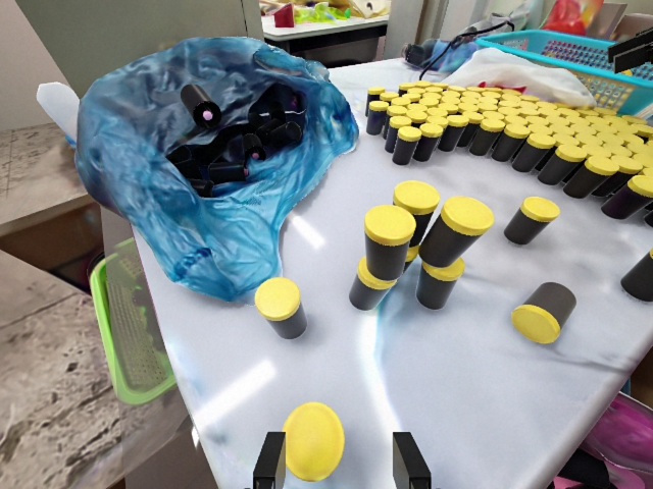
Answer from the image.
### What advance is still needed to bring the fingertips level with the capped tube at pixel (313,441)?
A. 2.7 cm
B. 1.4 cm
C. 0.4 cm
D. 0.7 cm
A

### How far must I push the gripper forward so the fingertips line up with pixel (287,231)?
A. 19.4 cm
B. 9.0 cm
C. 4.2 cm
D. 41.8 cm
A

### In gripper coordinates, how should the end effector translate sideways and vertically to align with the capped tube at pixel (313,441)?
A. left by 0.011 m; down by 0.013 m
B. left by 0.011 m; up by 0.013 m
A

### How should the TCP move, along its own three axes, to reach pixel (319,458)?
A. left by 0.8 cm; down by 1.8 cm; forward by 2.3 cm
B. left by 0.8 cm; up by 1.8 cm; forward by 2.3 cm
A

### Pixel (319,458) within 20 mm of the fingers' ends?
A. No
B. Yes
A

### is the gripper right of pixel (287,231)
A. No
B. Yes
B

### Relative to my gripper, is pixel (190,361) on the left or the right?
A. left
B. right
A

